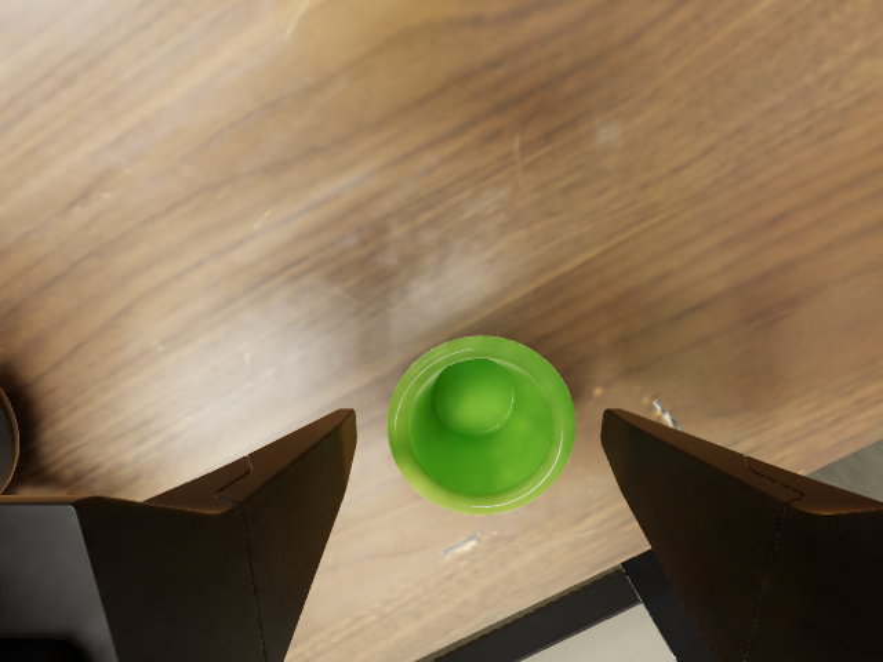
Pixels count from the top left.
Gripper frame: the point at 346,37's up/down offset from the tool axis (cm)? Shift 10.8 centimetres up to line up.
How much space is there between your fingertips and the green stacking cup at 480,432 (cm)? My estimate: 2.9 centimetres.
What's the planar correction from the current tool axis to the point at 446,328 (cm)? The gripper should go 0.9 centimetres left and 2.0 centimetres up.
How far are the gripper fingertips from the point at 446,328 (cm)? That's about 3.8 centimetres.
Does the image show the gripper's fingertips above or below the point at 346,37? In the image, the gripper's fingertips are below the point at 346,37.
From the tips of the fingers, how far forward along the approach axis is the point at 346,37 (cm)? 3.9 centimetres along the approach axis.
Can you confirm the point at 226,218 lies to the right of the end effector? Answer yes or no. no
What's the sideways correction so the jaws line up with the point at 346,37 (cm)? Close to 3.9 centimetres left.
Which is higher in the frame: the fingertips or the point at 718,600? The fingertips are higher in the frame.
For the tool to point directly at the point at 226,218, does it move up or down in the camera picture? Camera frame says up.
